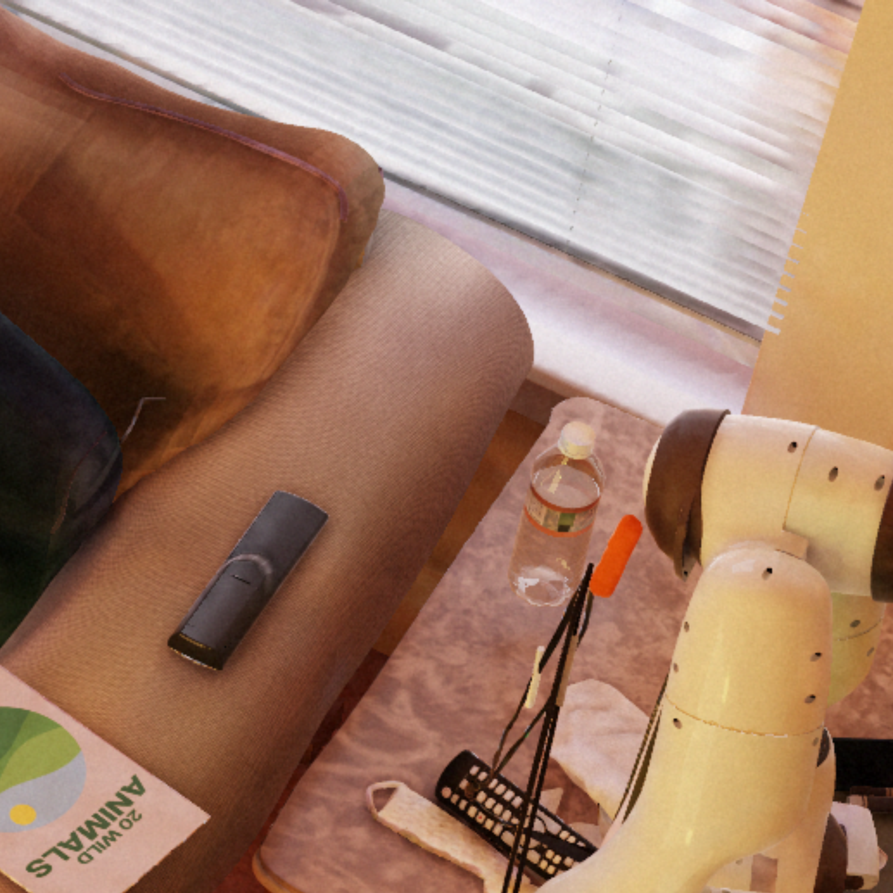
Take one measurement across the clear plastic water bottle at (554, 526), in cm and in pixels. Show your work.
Physical size ≈ 6.3 cm
Opposite edges: (520, 518), (591, 535)
Size in pixels = √((591 − 520)² + (535 − 518)²) = 73 px
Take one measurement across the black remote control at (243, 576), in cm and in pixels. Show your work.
Physical size ≈ 4.9 cm
Opposite edges: (224, 563), (272, 597)
Size in pixels = √((272 − 224)² + (597 − 563)²) = 59 px
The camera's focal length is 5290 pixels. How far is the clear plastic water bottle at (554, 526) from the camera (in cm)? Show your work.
Distance = focal length × physical size / size in pixels = 5290 × 6.3 / 73 = 456.5 cm
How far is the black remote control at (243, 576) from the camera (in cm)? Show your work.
Distance = focal length × physical size / size in pixels = 5290 × 4.9 / 59 = 439.3 cm
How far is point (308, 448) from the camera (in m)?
4.47
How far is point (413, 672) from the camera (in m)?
4.51
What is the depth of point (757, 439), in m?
3.62
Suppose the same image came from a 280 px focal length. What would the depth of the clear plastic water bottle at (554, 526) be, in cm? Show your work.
Distance = focal length × physical size / size in pixels = 280 × 6.3 / 73 = 24.2 cm
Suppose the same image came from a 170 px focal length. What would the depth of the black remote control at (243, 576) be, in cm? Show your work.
Distance = focal length × physical size / size in pixels = 170 × 4.9 / 59 = 14.1 cm
